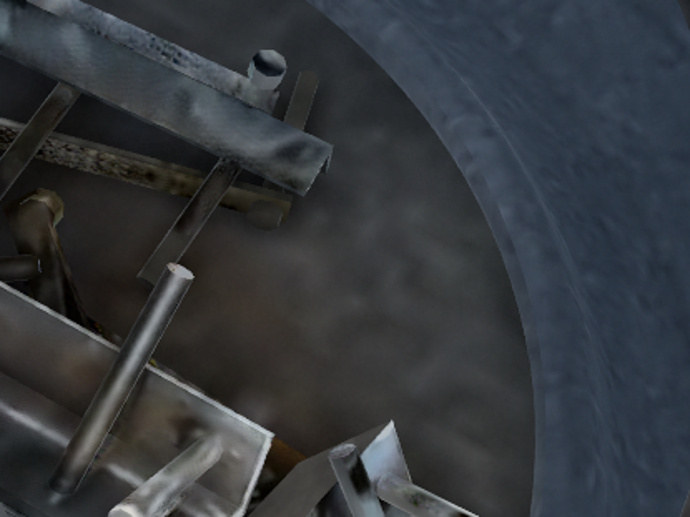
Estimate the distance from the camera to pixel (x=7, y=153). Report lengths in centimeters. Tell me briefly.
Pixel (x=7, y=153) has a depth from the camera of 43.7 cm.
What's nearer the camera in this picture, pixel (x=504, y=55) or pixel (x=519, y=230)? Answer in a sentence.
Comparing how far pixel (x=504, y=55) and pixel (x=519, y=230) are from the camera, the nearer is pixel (x=519, y=230).
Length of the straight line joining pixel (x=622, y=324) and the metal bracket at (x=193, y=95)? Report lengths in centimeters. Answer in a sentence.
The distance separating pixel (x=622, y=324) and the metal bracket at (x=193, y=95) is roughly 16.1 cm.
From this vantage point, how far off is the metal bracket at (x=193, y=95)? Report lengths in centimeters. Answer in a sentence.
From the lens, the metal bracket at (x=193, y=95) is about 44.4 cm away.
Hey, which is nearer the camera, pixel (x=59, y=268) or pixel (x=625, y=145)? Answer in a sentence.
In this photo, of pixel (x=59, y=268) and pixel (x=625, y=145), the one closer to the camera is pixel (x=59, y=268).
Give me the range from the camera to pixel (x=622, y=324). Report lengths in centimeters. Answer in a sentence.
From where the picture was taken, pixel (x=622, y=324) is about 44.7 cm away.
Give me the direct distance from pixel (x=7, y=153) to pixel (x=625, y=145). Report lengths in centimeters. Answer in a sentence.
Measured in 3D, the distance from pixel (x=7, y=153) to pixel (x=625, y=145) is 22.3 cm.
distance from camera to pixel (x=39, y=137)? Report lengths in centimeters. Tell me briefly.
In camera coordinates, pixel (x=39, y=137) has a depth of 44.1 cm.
